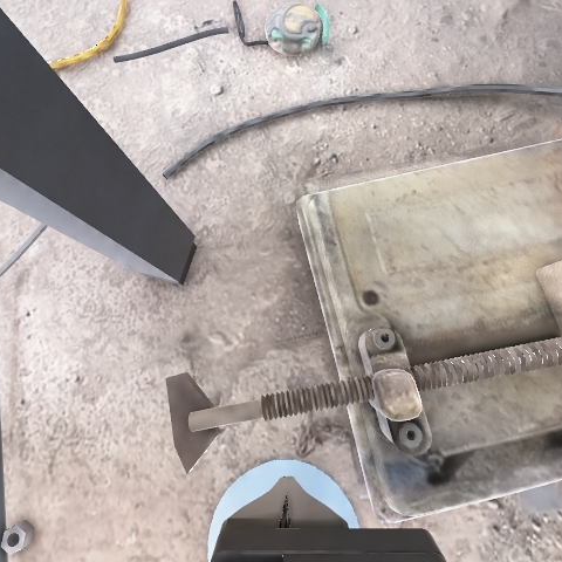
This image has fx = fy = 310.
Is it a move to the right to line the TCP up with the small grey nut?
No.

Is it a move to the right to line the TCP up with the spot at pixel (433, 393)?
Yes.

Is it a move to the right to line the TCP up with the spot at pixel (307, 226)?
Yes.

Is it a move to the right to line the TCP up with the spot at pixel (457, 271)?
Yes.

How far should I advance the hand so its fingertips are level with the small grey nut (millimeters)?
69 millimetres.

